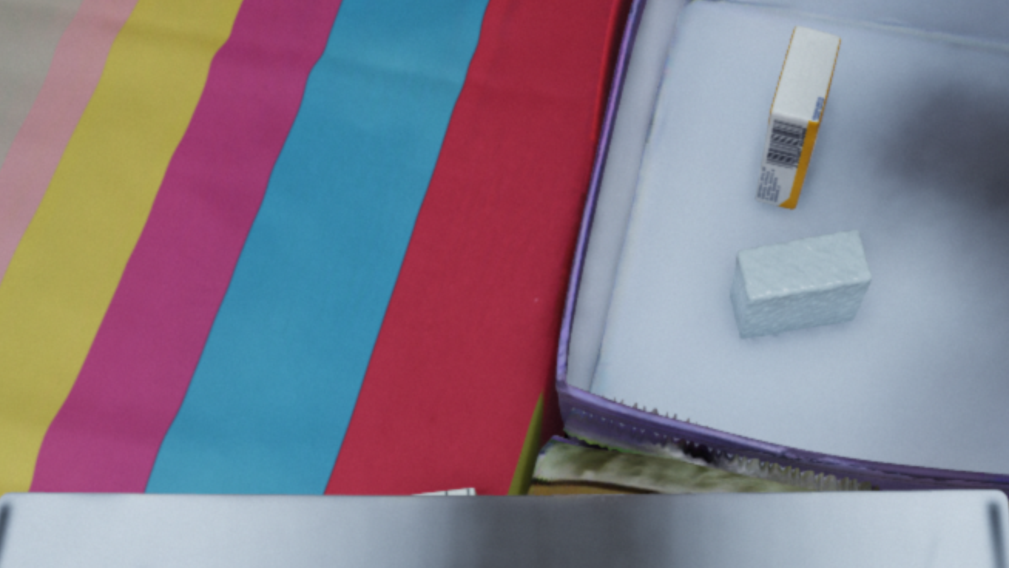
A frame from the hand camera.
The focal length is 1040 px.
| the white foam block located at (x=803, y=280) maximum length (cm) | 7 |
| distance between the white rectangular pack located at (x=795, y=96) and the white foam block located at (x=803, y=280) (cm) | 8 |
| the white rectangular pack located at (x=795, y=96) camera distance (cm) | 47 |
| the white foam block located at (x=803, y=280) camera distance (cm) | 47 |
